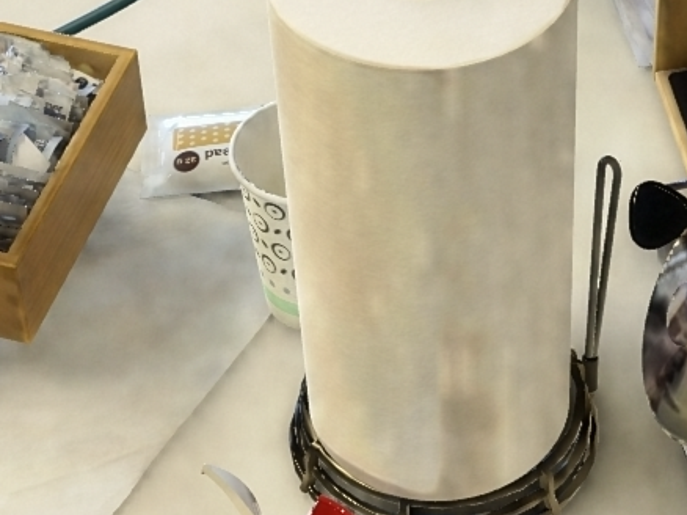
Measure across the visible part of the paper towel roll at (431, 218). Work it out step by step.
True size ≈ 13.9 cm
Edges: (288, 218), (573, 218)
Size in pixels = 573 - 288 = 285 px
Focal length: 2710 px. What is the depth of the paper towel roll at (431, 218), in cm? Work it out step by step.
Distance = focal length × true size / size in pixels = 2710 × 13.9 / 285 = 132.2 cm
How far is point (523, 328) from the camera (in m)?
1.34
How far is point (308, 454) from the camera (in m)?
1.44
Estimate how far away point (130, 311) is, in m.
1.55
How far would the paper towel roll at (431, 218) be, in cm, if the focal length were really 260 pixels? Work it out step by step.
Distance = focal length × true size / size in pixels = 260 × 13.9 / 285 = 12.7 cm
